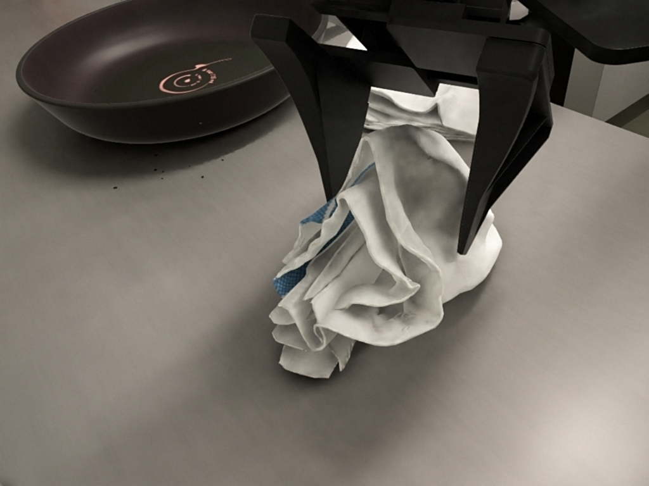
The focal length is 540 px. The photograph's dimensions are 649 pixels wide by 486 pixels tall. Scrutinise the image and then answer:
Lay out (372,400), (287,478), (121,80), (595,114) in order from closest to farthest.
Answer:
(287,478) < (372,400) < (121,80) < (595,114)

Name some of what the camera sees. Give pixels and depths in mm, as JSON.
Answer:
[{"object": "crumpled white towel", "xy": [407, 264], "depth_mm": 258}]

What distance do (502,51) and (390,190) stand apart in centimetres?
7.1

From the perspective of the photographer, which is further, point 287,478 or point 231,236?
point 231,236

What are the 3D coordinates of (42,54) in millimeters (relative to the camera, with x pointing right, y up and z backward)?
(-297, 199, -572)

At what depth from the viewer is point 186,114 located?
0.452 m

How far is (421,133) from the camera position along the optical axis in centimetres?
29.2

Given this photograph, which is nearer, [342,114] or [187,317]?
[342,114]

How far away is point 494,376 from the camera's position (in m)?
0.283

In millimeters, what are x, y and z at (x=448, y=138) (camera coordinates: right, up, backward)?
(104, 88, -454)

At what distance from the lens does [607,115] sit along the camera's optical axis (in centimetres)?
191.2

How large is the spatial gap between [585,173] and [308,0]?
0.356m

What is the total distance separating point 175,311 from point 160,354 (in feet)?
0.108

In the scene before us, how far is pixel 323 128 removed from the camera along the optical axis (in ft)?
0.906

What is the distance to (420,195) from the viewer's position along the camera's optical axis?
0.276m

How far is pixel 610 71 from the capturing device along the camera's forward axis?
1769mm

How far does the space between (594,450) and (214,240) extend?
0.871ft

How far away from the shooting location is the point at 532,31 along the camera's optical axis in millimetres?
187
